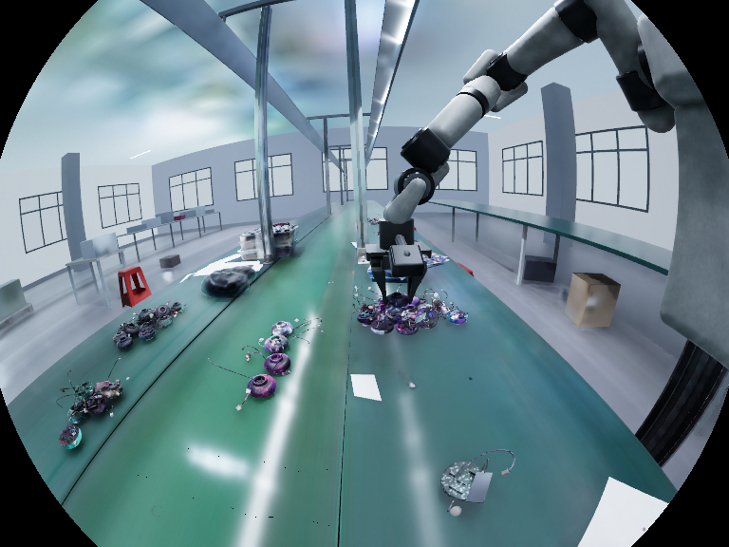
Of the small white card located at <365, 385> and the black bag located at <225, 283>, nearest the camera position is the small white card.
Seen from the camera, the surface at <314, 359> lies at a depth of 39 centimeters.
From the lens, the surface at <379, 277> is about 41 centimeters away.
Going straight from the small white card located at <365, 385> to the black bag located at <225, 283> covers 50 centimeters.
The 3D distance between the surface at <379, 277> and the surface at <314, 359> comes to 16 centimeters.
